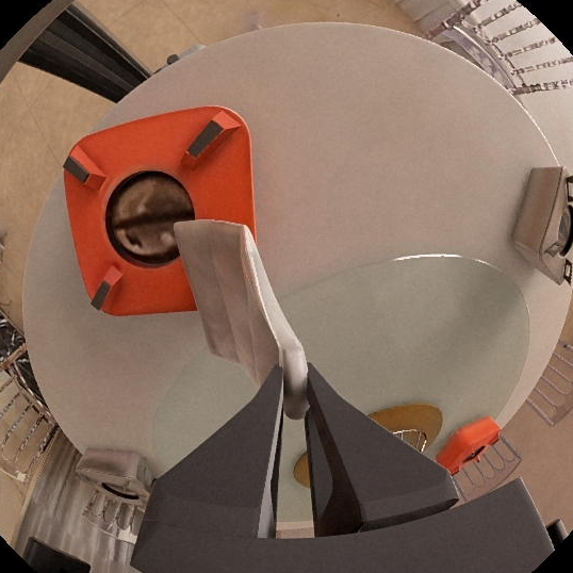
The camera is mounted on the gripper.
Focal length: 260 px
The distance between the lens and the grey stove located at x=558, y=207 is 223mm.
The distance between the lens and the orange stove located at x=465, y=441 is 460mm.
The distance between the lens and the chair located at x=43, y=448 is 495mm.
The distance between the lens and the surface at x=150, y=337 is 302mm.
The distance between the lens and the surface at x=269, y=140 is 234mm.
